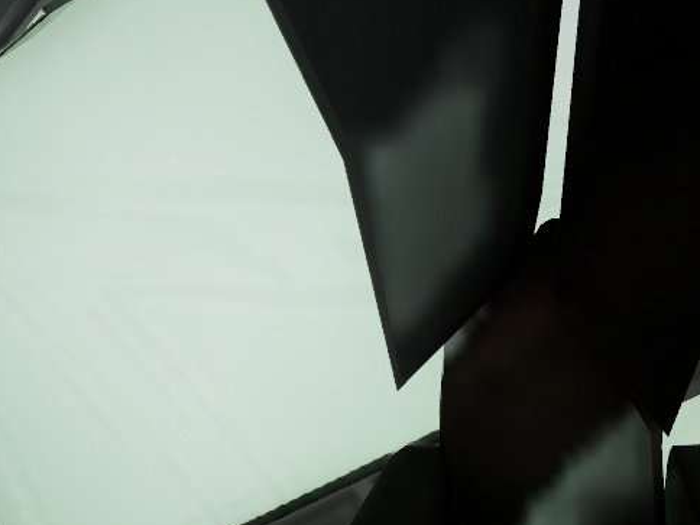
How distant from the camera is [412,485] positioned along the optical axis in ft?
0.278

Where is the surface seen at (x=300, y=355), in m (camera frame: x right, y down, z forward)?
(-0.006, 0.010, 0.163)

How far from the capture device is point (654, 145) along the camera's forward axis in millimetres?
71

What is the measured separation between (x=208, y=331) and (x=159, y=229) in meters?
0.013

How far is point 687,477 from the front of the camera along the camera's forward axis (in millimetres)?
84

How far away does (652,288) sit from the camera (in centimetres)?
7.4

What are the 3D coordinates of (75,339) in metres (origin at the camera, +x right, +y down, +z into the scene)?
(-0.031, 0.009, 0.165)

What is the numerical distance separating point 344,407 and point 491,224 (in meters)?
0.093

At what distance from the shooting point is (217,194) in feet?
0.514

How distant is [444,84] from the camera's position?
7.2 centimetres

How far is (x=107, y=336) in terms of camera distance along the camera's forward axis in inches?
6.48

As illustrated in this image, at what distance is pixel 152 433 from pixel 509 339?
95mm

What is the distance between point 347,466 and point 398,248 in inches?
3.76

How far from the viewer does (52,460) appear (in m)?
0.172

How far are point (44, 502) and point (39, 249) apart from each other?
0.033 meters

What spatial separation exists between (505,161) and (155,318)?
0.315 ft

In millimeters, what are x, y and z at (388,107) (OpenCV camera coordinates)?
(2, -8, 73)

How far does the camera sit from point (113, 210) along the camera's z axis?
6.24 inches
